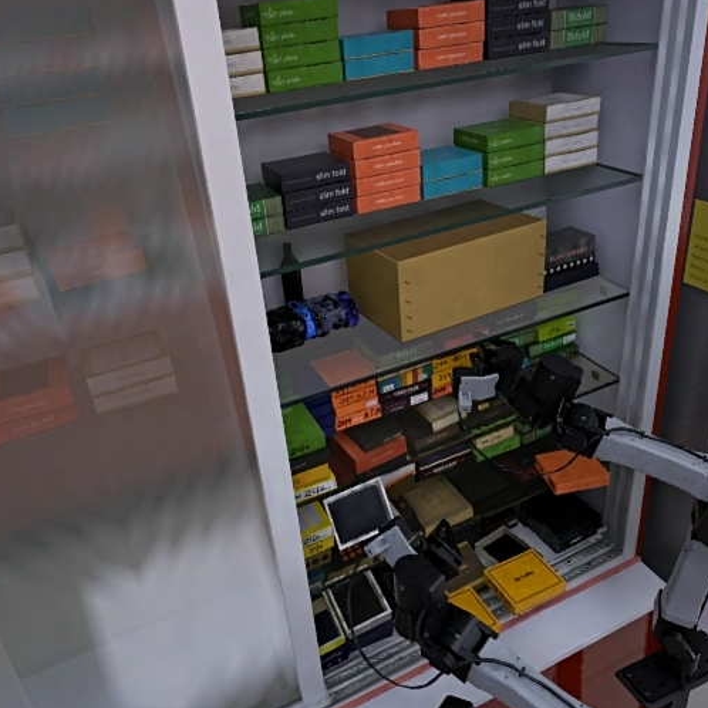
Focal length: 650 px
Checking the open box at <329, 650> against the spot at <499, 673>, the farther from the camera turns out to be the open box at <329, 650>.
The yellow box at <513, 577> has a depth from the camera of 139.0 centimetres.
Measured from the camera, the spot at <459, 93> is 122.0 centimetres away.
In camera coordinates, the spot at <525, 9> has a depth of 103.5 centimetres.
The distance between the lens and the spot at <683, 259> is 115.9 centimetres.
